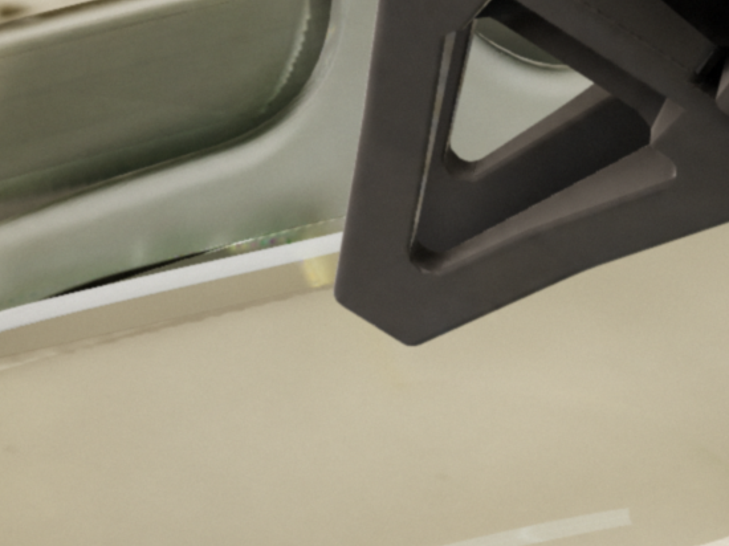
Query: The spot at (x=727, y=202) is how far from the camera? No need to be exact.
Result: 51 centimetres.
Query: For this image, determine the depth of the spot at (x=491, y=219). No need to be exact.
Result: 56 centimetres.
Query: Determine whether the spot at (x=492, y=239) is positioned at a distance of less than 20 centimetres from the camera.
Result: No.
Query: Range to the spot at (x=407, y=4)? No need to be exact.
Result: 50 centimetres.
Query: how far away is the spot at (x=520, y=243) from the camera in this shot
No need to be exact.
Result: 53 centimetres.
Query: The spot at (x=387, y=85) is how far from the camera? No need to be exact.
Result: 52 centimetres.
